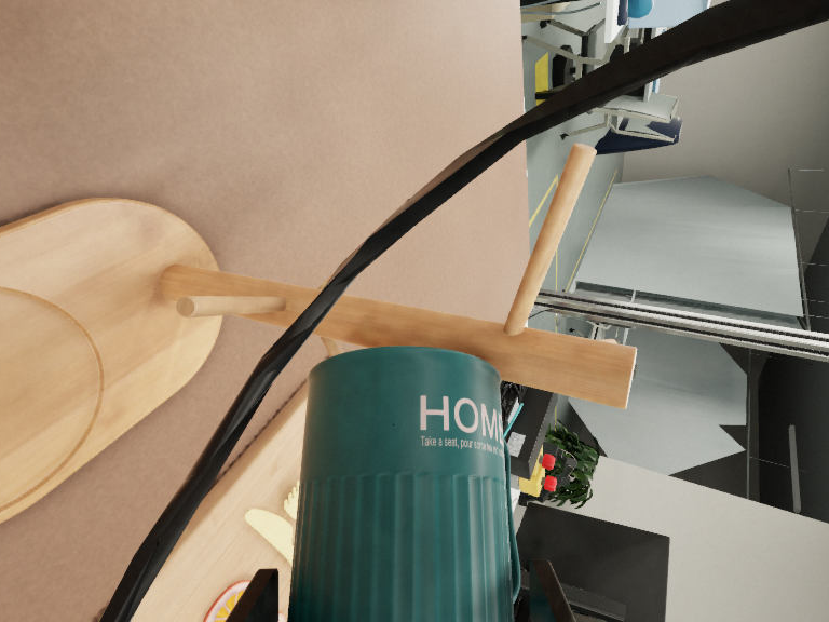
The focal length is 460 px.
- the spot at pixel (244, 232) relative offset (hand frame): left: 137 millimetres, then up: 156 millimetres, then forward: 186 millimetres
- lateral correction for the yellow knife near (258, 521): left: 141 millimetres
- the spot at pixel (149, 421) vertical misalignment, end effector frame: up: 20 millimetres
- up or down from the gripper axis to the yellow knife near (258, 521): down
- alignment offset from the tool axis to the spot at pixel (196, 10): left: 142 millimetres, then up: 289 millimetres
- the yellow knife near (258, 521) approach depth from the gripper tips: 222 millimetres
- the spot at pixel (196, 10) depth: 293 millimetres
